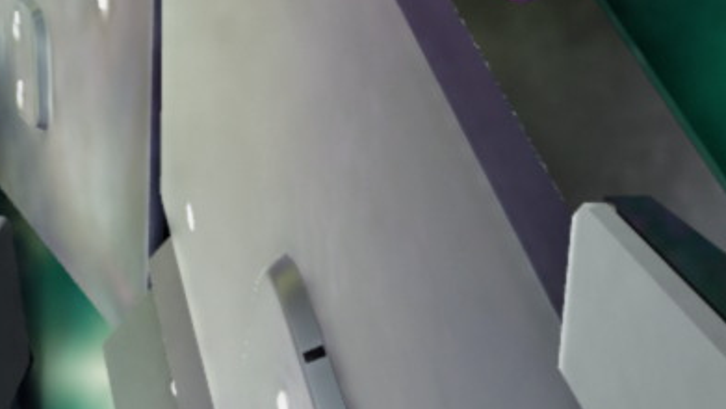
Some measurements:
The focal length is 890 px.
The depth at pixel (632, 183) is 26.3 centimetres.
The z-distance from the camera to pixel (426, 90) is 12.7 centimetres.
The range from the camera to pixel (500, 289) is 11.3 centimetres.
The extra depth of pixel (186, 382) over pixel (595, 300) is 32.5 centimetres.
